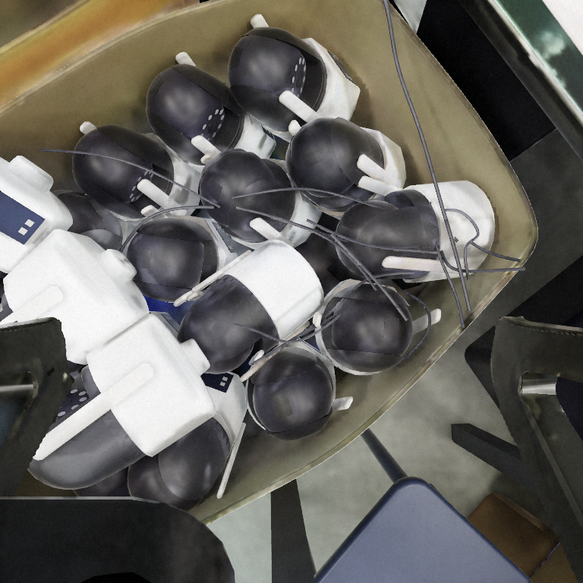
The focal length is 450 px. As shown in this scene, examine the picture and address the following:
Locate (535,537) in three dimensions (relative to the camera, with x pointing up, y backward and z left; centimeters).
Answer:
(-50.6, -93.0, -50.3)

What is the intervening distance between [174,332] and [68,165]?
0.303m

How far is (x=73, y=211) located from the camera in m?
0.599

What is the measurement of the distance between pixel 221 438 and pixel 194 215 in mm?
403

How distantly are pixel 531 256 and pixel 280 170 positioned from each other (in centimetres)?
87.1

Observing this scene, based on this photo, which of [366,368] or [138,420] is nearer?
[138,420]

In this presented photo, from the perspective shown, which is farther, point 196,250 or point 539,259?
point 539,259

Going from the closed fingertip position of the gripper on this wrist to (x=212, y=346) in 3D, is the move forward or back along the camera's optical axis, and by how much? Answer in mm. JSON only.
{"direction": "forward", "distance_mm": 455}

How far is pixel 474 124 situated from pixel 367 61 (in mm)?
203

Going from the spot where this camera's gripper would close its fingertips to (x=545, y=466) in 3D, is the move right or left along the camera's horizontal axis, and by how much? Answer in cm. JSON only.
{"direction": "right", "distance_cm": 4.6}

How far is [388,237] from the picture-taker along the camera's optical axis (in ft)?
1.771

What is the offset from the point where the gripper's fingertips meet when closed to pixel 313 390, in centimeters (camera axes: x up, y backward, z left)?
(-10.7, -44.2, -2.8)

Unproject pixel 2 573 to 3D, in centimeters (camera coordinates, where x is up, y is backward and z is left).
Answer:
(-0.9, -1.4, 0.9)

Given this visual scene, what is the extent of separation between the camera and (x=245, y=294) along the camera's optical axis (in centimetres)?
56.9

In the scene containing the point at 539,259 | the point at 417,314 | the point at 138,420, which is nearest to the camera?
the point at 138,420

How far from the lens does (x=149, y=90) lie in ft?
1.912

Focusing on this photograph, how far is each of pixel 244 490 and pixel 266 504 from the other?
664 mm

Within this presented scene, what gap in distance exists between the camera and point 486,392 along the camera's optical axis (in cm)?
116.7

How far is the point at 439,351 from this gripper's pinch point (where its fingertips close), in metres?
0.468

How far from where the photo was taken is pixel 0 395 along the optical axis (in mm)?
85

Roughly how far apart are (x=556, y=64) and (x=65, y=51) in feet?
1.729

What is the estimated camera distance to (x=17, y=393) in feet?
0.278

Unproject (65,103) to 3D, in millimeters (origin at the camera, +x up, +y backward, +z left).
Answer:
(232, -557, 279)

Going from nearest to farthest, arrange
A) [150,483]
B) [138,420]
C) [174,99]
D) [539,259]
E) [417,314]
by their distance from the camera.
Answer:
[138,420] < [150,483] < [174,99] < [417,314] < [539,259]

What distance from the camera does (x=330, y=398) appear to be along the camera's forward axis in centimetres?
56.3

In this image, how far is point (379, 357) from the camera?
531mm

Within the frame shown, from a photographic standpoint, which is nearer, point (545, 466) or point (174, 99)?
point (545, 466)
